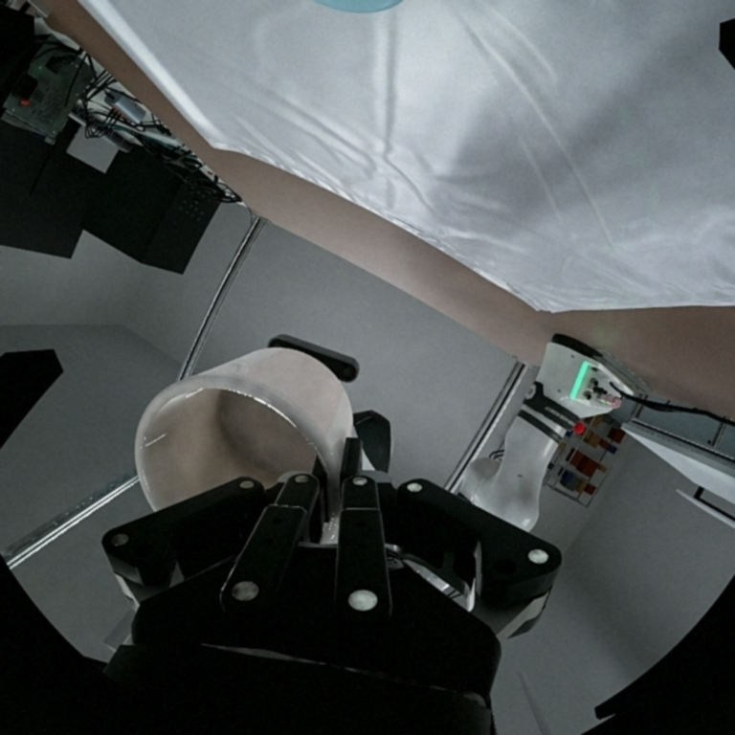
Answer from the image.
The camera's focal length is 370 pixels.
Is the surface at (528, 315) located more distant from the camera compared to the surface at (331, 147)? True or false?
True
How far into the scene is the surface at (69, 196), counting from the camera in cm?
About 87.0cm
Need the closer of the surface at (379, 82) and the surface at (688, 118) to the camera.
The surface at (688, 118)
Between the surface at (604, 290) and the surface at (334, 398), which is further from where the shot was taken?
The surface at (604, 290)
